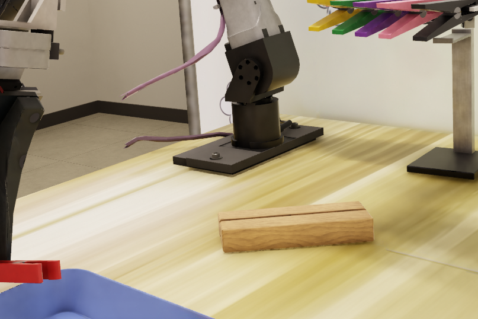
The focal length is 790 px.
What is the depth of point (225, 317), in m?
0.614
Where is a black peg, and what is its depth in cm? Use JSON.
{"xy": [451, 17], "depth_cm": 58.7}
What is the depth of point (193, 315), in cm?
54.7
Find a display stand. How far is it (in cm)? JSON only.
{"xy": [470, 167], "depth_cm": 88.9}
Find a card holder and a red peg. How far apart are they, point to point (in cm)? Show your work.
Card holder: at (293, 228), depth ≈ 72.9 cm
Red peg: at (26, 272), depth ≈ 50.5 cm
Offset in the image plane ≈ 21.8 cm
Depth offset = 72.9 − 50.5 = 22.4 cm
Total distance = √(offset in the image plane² + depth offset²) = √(21.8² + 22.4²) = 31.3 cm
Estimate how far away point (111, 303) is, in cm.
60.9
